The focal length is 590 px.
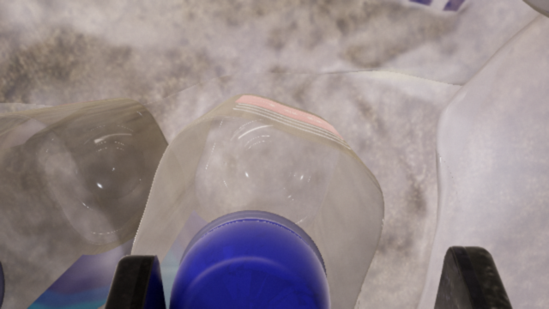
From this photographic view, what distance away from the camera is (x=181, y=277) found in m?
0.108

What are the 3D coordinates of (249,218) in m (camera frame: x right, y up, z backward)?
(-0.005, -0.013, -0.121)

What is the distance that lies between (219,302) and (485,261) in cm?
4.6

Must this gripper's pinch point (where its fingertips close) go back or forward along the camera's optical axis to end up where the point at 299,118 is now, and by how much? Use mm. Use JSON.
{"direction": "forward", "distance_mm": 98}

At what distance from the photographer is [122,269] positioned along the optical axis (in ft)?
0.319

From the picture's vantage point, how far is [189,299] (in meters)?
0.104

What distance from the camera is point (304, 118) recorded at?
215 mm

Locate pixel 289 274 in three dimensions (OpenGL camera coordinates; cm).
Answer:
(0.3, -2.1, -10.3)

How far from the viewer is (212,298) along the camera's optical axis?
0.340ft

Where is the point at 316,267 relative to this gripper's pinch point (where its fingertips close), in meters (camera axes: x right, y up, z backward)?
(0.002, 0.002, 0.000)

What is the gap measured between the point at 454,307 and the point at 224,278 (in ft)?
0.129

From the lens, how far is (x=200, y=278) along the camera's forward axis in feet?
0.339

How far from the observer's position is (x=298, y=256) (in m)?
0.108

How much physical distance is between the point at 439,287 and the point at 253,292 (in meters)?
0.034

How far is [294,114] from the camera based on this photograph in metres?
0.220

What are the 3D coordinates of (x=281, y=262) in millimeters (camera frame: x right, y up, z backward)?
(1, -19, -104)

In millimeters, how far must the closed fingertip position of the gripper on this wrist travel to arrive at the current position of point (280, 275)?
9

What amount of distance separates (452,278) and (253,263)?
3.4 centimetres

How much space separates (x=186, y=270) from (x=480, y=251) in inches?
2.03

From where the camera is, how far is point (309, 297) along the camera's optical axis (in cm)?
10.4

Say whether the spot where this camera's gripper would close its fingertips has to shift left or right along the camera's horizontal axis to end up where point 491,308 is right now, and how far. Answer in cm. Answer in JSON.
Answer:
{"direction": "right", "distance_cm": 2.7}
